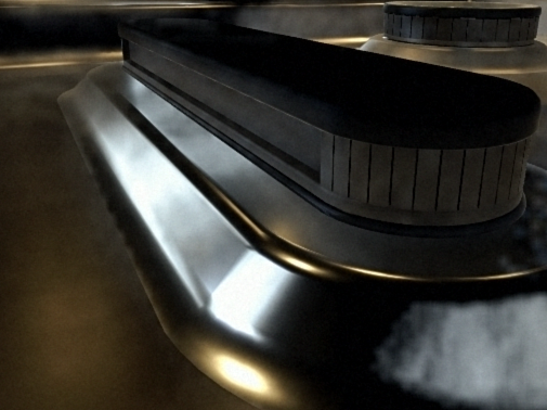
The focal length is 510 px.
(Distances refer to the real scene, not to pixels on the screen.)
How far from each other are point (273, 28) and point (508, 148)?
1.206 feet

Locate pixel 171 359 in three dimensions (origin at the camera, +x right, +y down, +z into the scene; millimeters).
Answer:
(-16, 23, 83)

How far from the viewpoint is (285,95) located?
4.05 inches

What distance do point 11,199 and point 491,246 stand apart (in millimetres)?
120

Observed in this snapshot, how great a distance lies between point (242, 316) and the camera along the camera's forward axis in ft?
0.28

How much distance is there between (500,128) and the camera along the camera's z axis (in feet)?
0.27

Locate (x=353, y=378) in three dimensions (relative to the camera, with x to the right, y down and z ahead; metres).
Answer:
(0.011, 0.024, 0.074)

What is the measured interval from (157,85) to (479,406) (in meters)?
0.17

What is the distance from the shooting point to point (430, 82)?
0.10 meters

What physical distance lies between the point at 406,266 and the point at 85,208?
8.8 cm

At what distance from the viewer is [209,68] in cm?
14.0

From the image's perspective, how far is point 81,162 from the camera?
0.17 metres

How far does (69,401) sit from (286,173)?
0.192ft

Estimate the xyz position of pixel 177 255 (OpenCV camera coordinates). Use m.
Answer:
(-0.019, 0.010, 0.105)

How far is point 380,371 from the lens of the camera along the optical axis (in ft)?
0.24

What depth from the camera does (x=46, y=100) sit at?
0.25m

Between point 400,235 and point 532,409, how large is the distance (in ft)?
0.11

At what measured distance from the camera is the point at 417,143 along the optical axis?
3.24 inches

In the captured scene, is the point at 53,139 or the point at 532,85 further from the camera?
the point at 532,85
